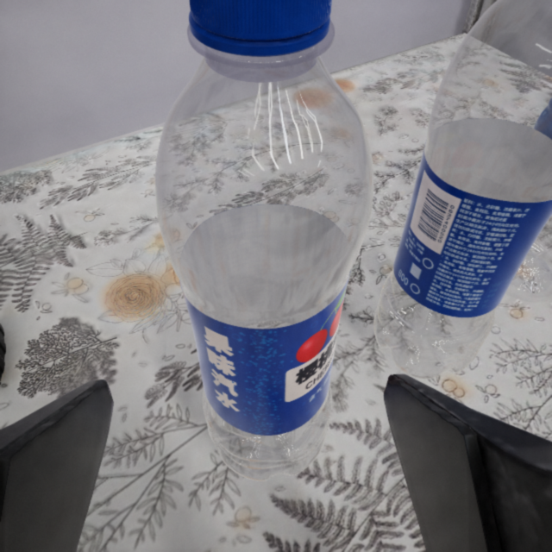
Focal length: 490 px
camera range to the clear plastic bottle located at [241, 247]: 5 inches
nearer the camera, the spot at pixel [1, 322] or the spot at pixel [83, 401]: the spot at pixel [83, 401]
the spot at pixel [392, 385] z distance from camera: 6 inches
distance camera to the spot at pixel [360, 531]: 9 inches
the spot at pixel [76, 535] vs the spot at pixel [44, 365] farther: the spot at pixel [44, 365]
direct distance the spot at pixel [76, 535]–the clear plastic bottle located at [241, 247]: 3 inches
